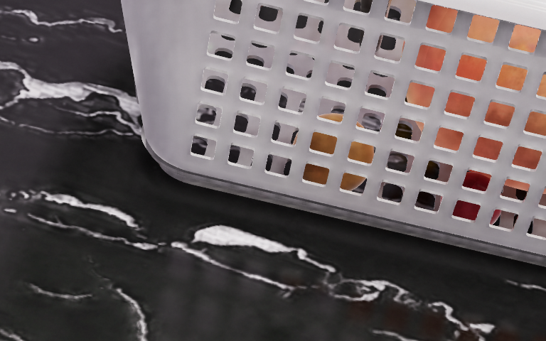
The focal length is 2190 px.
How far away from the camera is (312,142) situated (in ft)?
1.969

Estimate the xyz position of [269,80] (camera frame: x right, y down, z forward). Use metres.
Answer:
(-0.001, -0.023, 0.569)

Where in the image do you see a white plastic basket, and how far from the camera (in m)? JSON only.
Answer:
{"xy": [158, 55], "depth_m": 0.574}

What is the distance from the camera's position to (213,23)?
55.7cm

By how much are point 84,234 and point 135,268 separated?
18 millimetres

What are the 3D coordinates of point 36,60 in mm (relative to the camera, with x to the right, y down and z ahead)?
(-70, -33, 651)

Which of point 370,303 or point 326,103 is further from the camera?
point 326,103

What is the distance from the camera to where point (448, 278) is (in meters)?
0.602

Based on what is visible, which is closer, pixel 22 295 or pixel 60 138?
pixel 22 295

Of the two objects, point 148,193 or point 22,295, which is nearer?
point 22,295

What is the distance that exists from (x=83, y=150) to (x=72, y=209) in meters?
0.028

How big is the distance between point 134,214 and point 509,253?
105 mm

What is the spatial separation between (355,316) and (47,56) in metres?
0.135

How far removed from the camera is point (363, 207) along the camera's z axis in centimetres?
60.4

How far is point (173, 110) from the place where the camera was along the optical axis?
0.588 m

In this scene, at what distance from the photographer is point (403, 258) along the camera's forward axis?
60.6 centimetres

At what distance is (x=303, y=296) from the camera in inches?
23.03

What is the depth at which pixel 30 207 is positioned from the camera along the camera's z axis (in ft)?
1.949
